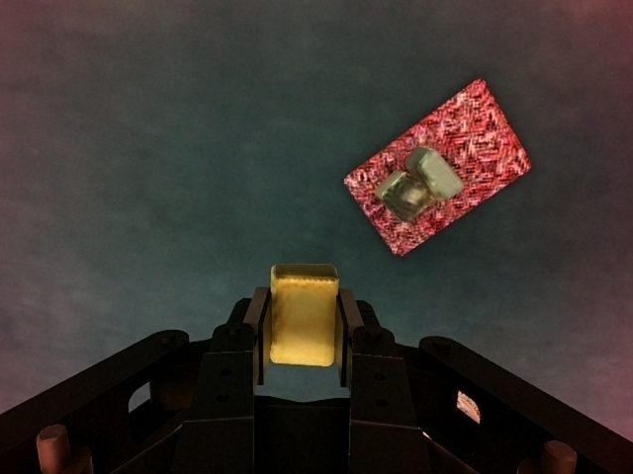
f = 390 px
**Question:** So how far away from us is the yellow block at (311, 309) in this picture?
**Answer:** 14.7 centimetres

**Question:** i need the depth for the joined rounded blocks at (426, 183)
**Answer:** 18.8 centimetres

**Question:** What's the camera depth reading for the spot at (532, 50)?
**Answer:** 20.0 centimetres

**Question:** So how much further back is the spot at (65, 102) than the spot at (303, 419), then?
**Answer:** 11.2 centimetres

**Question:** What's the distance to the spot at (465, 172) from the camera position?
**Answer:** 21.2 centimetres

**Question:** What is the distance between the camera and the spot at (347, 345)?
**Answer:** 12.3 centimetres

